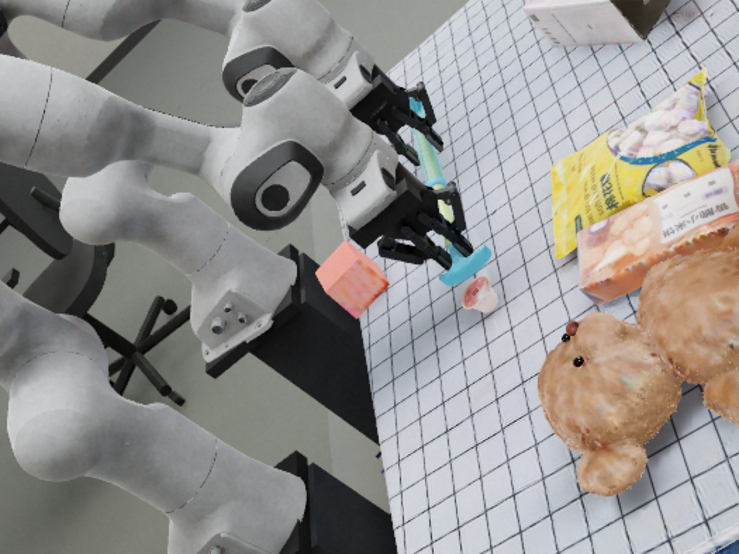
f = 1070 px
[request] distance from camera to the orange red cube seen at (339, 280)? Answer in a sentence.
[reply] Along the camera's viewing axis, the orange red cube seen at (339, 280) is 1.54 m out.
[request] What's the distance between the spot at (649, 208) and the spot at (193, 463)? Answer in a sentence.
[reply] The straight-line distance between the spot at (649, 208) and the spot at (193, 463) is 0.61 m.
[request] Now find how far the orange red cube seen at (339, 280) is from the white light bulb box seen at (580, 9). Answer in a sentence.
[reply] The direct distance between the white light bulb box seen at (580, 9) and the orange red cube seen at (339, 280) works out to 0.52 m.
